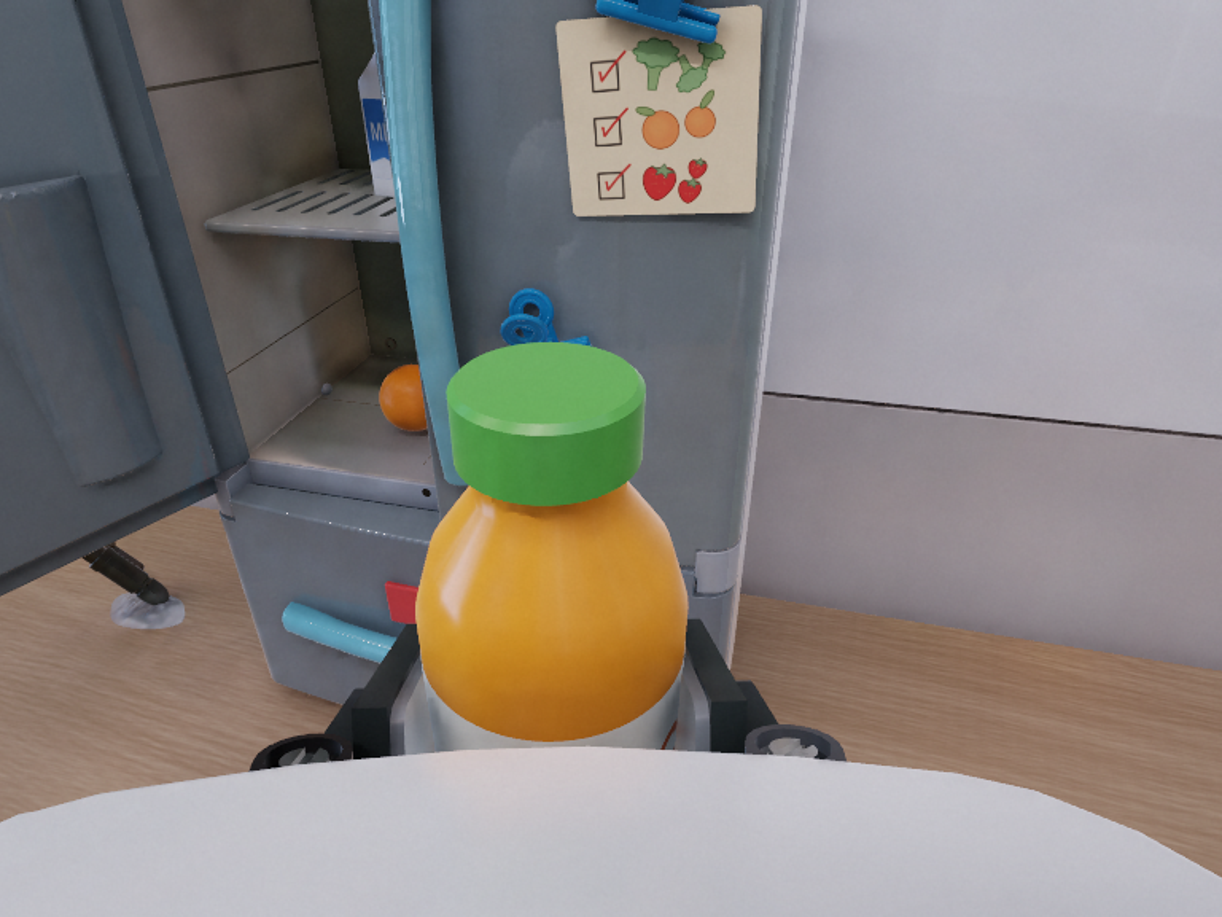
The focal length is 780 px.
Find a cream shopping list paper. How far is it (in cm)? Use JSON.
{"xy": [681, 147], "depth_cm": 34.2}
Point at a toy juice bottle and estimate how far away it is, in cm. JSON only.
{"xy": [559, 616], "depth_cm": 10.0}
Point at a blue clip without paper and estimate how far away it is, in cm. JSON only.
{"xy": [543, 331], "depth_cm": 38.0}
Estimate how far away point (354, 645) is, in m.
0.544
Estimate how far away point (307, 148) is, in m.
0.587
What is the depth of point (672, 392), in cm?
40.8
